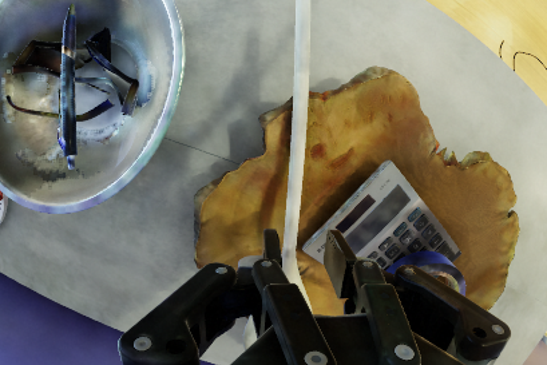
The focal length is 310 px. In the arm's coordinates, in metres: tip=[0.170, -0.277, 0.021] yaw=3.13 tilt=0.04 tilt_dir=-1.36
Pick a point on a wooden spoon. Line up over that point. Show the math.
Wooden spoon: pixel (302, 18)
Going straight down, the gripper lands at: (291, 224)
Error right in the image ≈ 0.000 m
Error up in the image ≈ 0.137 m
Image right, in the arm's axes = (cos(yaw), sin(yaw)) = (cos(3.13), sin(3.13)) = (-1.000, 0.012)
Image up, in the arm's axes = (-sin(yaw), cos(yaw)) = (-0.012, -1.000)
Move = error right × image right + error up × image up = 0.000 × (-1.000, 0.012) + 0.137 × (-0.012, -1.000) = (-0.002, -0.137) m
New position = tip + move = (0.170, -0.277) + (-0.002, -0.137) = (0.168, -0.414) m
Distance to move = √((-0.002)² + (-0.137)²) = 0.137 m
Lined up already (within 0.02 m)? 0.137 ≥ 0.02, so no
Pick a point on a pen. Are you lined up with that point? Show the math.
Pen: pixel (68, 75)
Going straight down, the gripper lands at: (291, 224)
Error right in the image ≈ -0.166 m
Error up in the image ≈ 0.108 m
Image right, in the arm's axes = (cos(yaw), sin(yaw)) = (cos(3.13), sin(3.13)) = (-1.000, 0.012)
Image up, in the arm's axes = (-sin(yaw), cos(yaw)) = (-0.012, -1.000)
Move = error right × image right + error up × image up = -0.166 × (-1.000, 0.012) + 0.108 × (-0.012, -1.000) = (0.165, -0.110) m
New position = tip + move = (0.170, -0.277) + (0.165, -0.110) = (0.335, -0.387) m
Distance to move = √(0.165² + (-0.110)²) = 0.198 m
Lined up (within 0.02 m)? 0.198 ≥ 0.02, so no
